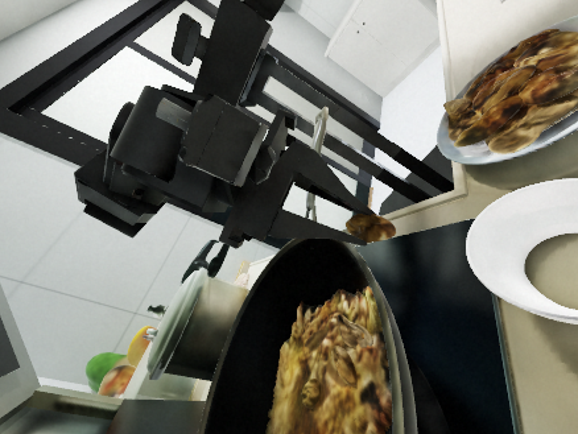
Estimate depth: the point at (107, 98).
A) 117.8 cm
B) 56.9 cm

A

How far off is the black frying pan at pixel (248, 380) from whoever took this picture?
A) 52.8 cm
B) 80.1 cm
C) 34.9 cm

C

The small white bowl at pixel (516, 234) is less than 10 cm from camera, true?
A) Yes
B) No

B

Which is farther from the spot the photo was taken from, the point at (420, 243) or the point at (479, 384)?
A) the point at (420, 243)
B) the point at (479, 384)

A

